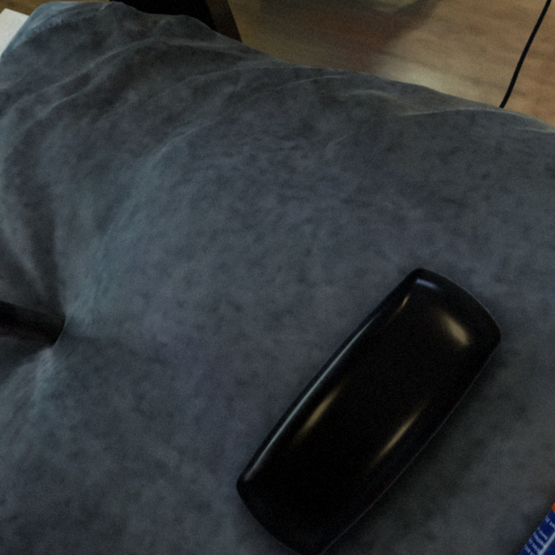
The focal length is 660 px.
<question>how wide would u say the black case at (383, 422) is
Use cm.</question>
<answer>roughly 6.5 centimeters</answer>
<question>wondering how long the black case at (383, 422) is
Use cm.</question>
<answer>roughly 15.7 centimeters</answer>
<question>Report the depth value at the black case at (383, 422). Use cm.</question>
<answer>roughly 32.1 centimeters</answer>
